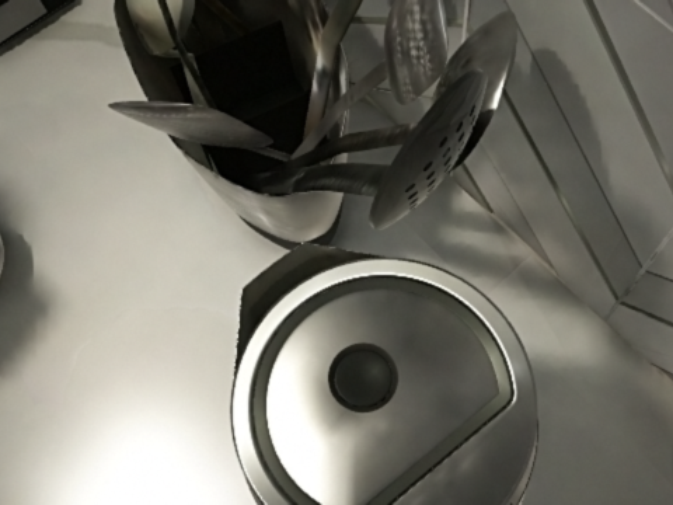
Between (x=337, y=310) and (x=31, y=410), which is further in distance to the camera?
(x=31, y=410)

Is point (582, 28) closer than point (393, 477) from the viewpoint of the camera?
No

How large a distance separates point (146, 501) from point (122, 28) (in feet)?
0.98

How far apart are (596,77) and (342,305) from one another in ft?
0.51

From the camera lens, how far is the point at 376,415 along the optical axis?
34.1 centimetres

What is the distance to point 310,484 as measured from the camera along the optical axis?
13.21 inches

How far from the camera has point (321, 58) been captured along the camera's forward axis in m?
0.51

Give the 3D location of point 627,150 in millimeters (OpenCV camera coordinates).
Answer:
(139, -49, 410)

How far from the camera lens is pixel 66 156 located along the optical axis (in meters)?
0.66

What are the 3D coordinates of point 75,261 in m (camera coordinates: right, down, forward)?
(-0.189, 0.007, 0.633)

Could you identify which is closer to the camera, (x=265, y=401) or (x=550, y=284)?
(x=265, y=401)

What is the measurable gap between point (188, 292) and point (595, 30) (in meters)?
0.35

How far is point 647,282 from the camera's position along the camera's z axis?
495mm

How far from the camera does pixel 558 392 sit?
1.875 ft

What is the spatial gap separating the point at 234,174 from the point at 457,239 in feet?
0.54

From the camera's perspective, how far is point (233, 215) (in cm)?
63.5

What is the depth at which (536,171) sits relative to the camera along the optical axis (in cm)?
50.8
